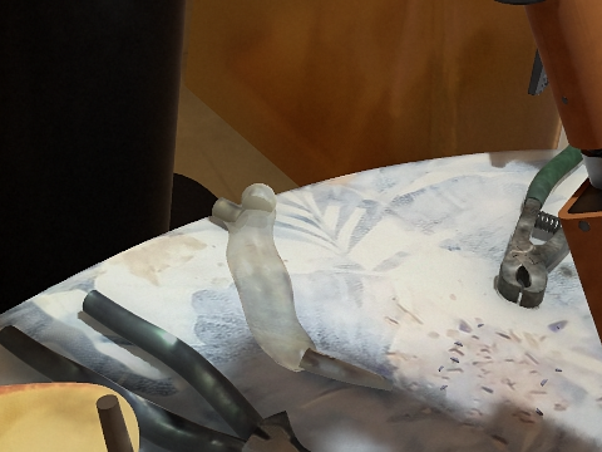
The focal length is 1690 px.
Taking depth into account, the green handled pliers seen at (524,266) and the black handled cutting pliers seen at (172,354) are 21.6 centimetres apart.
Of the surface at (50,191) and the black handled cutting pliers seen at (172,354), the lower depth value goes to the black handled cutting pliers seen at (172,354).
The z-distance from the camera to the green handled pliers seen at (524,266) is 96.3 centimetres.
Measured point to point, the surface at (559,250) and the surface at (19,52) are 38.6 centimetres apart.
